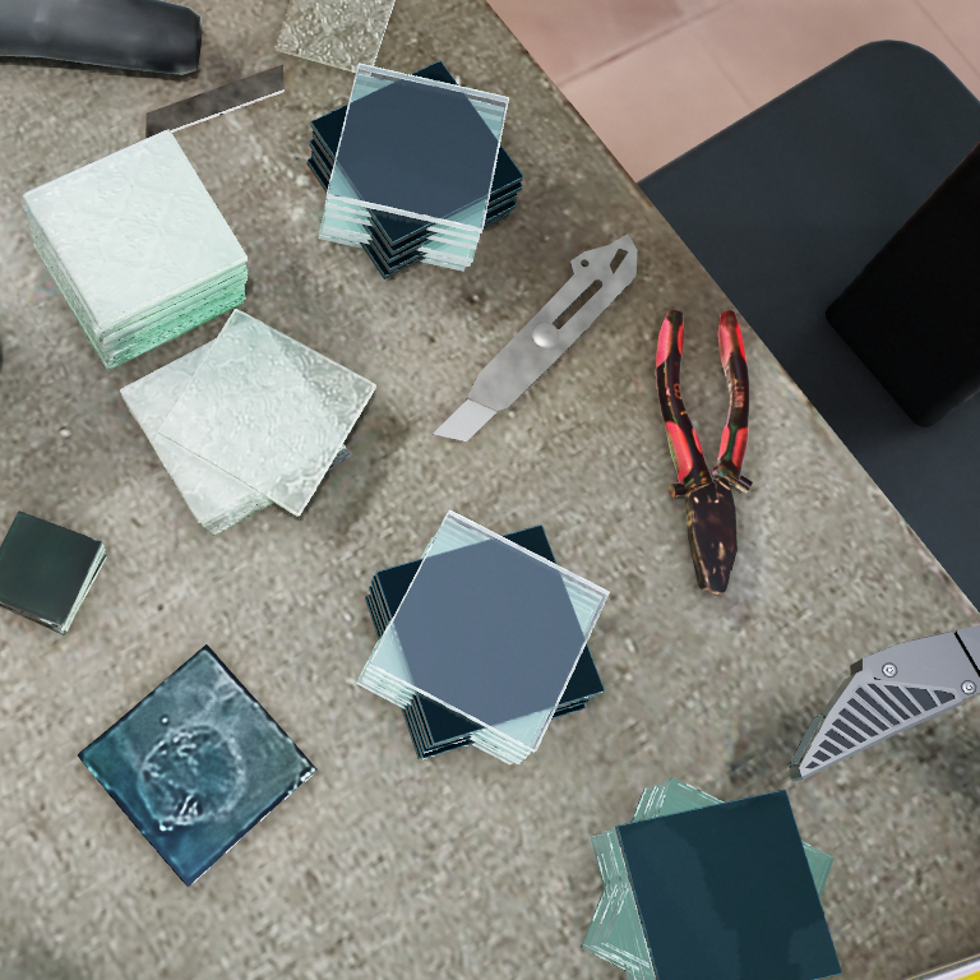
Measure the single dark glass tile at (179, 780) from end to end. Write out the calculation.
Real size ≈ 9.0 cm
Edges: (131, 822), (263, 708)
Size in pixels = √((263 − 131)² + (822 − 708)²) = 174 px
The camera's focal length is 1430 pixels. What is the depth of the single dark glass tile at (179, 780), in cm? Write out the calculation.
Distance = focal length × real size / size in pixels = 1430 × 9.0 / 174 = 74.0 cm
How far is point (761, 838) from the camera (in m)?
0.707
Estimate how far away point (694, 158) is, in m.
1.433
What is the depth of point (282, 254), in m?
0.863
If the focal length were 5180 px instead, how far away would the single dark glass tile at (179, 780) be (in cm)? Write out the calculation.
Distance = focal length × real size / size in pixels = 5180 × 9.0 / 174 = 267.9 cm
